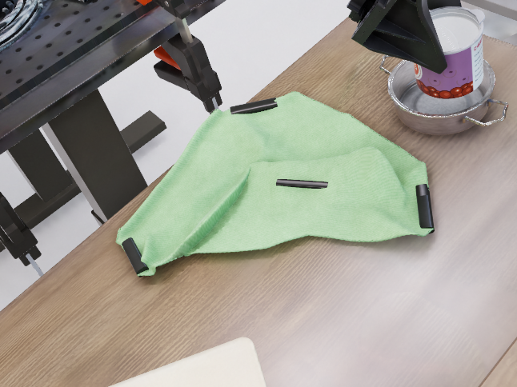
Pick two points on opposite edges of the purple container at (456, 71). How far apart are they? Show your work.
True size ≈ 6.1 cm
Opposite edges: (419, 87), (483, 60)
Apparent size = √((483 − 419)² + (87 − 60)²) = 69 px
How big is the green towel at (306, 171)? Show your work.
True size ≈ 25.3 cm
Opposite edges: (149, 194), (413, 156)
Apparent size = √((413 − 149)² + (194 − 156)²) = 267 px
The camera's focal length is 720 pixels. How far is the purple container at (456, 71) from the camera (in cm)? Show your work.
Depth = focal length × true size ÷ apparent size = 720 × 6.1 ÷ 69 = 63.7 cm
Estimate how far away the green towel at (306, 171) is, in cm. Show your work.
Depth = focal length × true size ÷ apparent size = 720 × 25.3 ÷ 267 = 68.2 cm
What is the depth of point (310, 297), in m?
0.586
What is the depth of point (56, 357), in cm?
59.7
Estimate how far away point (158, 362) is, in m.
0.574
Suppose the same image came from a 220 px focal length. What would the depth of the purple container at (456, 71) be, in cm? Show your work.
Depth = focal length × true size ÷ apparent size = 220 × 6.1 ÷ 69 = 19.4 cm
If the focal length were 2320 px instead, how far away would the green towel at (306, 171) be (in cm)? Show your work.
Depth = focal length × true size ÷ apparent size = 2320 × 25.3 ÷ 267 = 219.8 cm
